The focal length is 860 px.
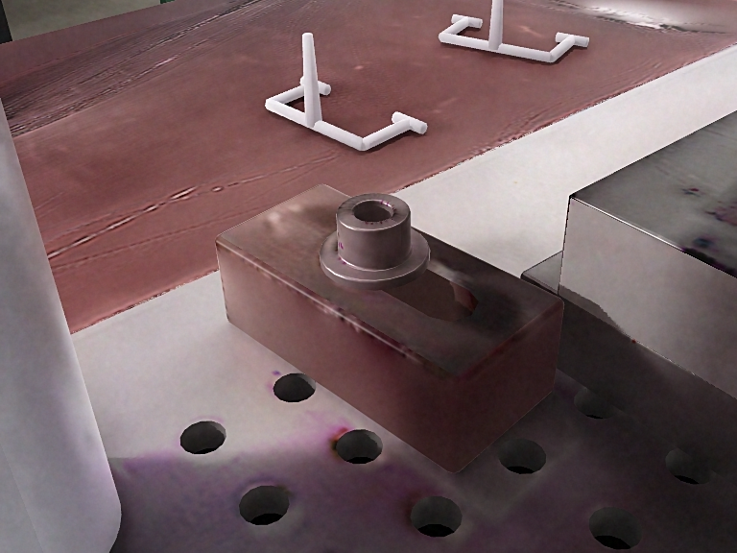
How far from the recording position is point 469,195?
27.9cm

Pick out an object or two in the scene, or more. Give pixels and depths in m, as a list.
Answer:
- brown clamp (392,313): 0.186 m

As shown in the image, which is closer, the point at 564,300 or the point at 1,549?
the point at 1,549

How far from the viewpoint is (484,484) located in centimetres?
18.1

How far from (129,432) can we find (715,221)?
0.135 metres

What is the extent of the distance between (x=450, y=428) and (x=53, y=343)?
0.079m

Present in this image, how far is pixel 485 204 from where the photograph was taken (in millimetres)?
274

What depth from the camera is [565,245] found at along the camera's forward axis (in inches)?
7.51

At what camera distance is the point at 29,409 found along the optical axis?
140 mm

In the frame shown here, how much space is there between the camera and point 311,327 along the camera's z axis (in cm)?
19.8

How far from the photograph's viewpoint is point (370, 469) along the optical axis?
185 mm

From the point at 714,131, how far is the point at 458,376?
92mm

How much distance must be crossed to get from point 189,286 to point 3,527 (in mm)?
105

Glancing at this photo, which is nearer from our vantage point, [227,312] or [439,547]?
[439,547]

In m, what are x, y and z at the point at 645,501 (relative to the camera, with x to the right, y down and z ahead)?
(0.057, 0.046, 0.176)

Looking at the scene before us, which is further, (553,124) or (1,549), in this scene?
(553,124)

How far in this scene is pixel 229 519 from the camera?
6.91 inches

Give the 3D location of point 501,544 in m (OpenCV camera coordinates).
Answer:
(0.026, 0.053, 0.169)
